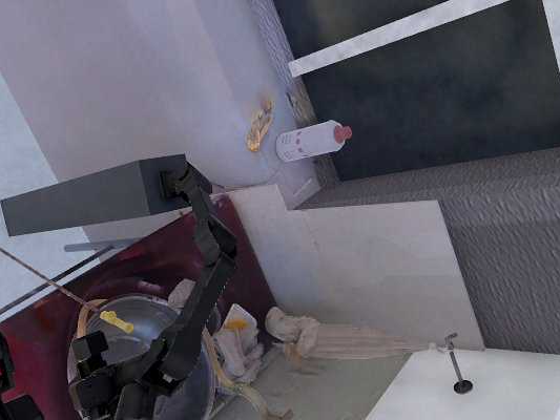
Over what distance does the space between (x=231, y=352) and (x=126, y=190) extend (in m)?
0.496

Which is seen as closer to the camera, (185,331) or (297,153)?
(185,331)

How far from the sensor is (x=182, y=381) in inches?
36.18

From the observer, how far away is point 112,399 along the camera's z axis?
0.943 metres

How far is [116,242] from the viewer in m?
1.893

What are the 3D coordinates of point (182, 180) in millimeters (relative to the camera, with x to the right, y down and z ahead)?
(-227, -70, 1262)

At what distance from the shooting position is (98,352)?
984 mm

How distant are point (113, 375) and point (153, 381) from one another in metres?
0.093

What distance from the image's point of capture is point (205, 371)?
1346mm

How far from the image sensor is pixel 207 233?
101.6 cm

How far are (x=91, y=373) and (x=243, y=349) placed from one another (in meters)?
0.561

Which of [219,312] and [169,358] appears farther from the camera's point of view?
[219,312]

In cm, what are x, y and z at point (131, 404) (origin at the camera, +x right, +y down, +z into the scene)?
(-23.7, 31.2, 87.2)

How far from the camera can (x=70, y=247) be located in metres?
2.150

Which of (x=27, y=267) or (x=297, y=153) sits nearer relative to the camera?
(x=27, y=267)

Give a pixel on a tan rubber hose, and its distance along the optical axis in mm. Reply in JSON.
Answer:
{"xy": [212, 353], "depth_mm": 1284}

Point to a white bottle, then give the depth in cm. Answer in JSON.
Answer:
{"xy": [318, 140], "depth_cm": 134.3}

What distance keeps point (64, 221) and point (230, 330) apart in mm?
662

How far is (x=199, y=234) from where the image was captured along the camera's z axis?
3.390 ft

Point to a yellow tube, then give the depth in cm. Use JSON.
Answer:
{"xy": [116, 320], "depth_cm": 109.7}

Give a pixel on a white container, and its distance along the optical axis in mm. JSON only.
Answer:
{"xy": [240, 312], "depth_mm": 1498}

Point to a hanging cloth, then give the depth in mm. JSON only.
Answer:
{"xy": [328, 344], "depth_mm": 1270}
